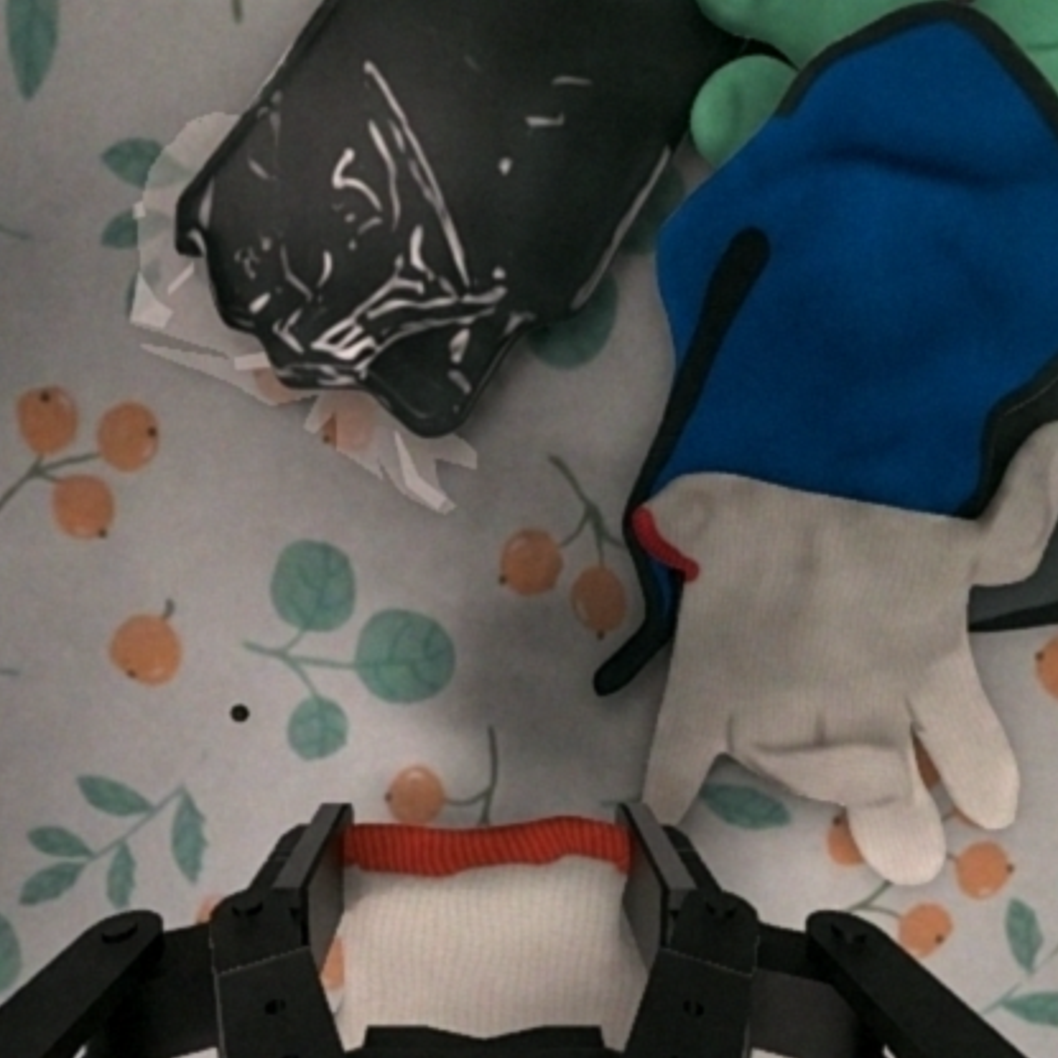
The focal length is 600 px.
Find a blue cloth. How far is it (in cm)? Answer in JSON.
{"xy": [995, 246], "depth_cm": 17.2}
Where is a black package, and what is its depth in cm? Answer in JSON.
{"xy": [529, 103], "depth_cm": 17.5}
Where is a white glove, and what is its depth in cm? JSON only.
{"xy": [832, 707], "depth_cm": 19.6}
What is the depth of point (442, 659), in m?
0.20
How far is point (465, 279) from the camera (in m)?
0.18
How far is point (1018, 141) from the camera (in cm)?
17.2
